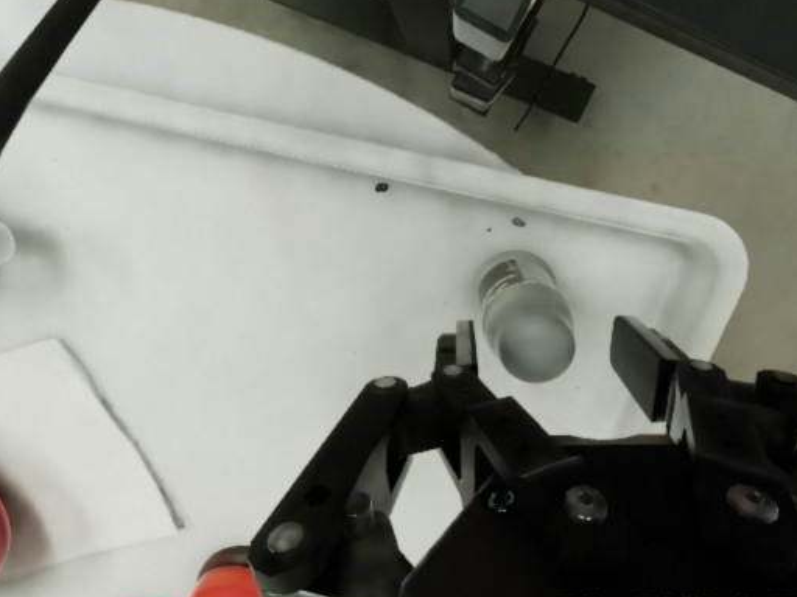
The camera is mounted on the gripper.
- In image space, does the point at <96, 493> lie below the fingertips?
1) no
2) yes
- 2
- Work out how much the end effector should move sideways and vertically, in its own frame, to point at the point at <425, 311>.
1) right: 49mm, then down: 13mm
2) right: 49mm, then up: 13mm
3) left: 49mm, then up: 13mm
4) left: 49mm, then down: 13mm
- 4
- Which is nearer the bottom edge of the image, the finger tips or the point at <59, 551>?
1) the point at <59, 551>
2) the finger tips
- 1
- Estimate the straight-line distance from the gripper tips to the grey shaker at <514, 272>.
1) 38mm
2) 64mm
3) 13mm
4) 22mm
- 1
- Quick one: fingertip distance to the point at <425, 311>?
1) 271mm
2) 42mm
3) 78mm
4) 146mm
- 3
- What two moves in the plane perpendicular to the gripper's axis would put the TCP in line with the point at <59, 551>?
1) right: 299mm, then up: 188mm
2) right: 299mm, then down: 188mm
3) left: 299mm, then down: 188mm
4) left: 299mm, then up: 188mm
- 3
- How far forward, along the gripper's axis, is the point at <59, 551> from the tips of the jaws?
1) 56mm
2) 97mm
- 1
